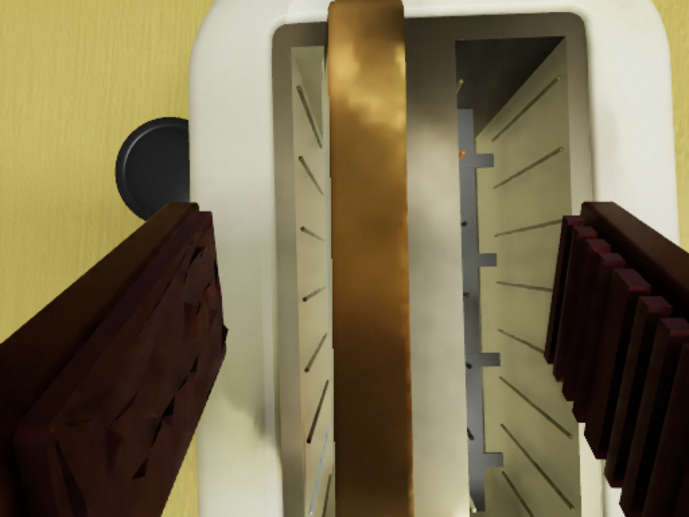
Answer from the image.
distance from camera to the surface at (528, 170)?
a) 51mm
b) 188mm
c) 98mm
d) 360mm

b

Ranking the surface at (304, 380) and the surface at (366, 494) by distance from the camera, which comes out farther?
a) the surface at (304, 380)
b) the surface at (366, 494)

a

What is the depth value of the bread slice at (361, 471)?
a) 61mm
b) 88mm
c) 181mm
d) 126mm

d

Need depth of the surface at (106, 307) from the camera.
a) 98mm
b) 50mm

b

